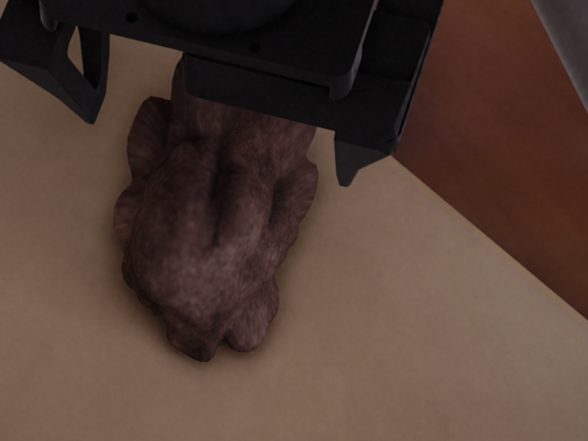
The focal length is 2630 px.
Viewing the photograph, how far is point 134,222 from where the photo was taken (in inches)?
36.05

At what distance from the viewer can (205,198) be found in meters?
0.913

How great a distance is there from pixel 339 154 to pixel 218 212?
0.072 m

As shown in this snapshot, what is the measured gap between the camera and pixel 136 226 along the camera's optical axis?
0.913m

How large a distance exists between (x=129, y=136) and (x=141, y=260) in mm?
62

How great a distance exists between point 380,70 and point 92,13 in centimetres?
9.4

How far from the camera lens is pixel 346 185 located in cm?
90.5

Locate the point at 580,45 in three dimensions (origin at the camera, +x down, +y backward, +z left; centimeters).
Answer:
(-4.4, -66.1, -7.2)

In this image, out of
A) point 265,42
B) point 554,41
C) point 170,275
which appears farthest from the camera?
point 170,275

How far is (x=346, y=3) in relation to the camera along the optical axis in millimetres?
827

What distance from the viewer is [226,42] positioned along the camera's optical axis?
81.8cm

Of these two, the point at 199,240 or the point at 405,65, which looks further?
the point at 199,240

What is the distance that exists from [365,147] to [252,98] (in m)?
0.039

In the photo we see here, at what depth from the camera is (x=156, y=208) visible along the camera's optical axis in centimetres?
91.2

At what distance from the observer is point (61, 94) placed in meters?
0.883

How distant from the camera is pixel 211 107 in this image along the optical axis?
94.5cm

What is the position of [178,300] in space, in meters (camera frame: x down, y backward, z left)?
(0.028, -0.904, 0.040)

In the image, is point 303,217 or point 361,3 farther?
point 303,217

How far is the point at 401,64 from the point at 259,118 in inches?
4.58

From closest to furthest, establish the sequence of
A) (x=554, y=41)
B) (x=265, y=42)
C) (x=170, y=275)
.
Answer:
(x=554, y=41), (x=265, y=42), (x=170, y=275)

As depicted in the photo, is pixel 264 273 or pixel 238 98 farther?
pixel 264 273

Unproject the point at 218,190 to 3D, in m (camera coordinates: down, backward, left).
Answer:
(-0.010, -0.919, 0.026)

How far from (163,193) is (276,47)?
113mm
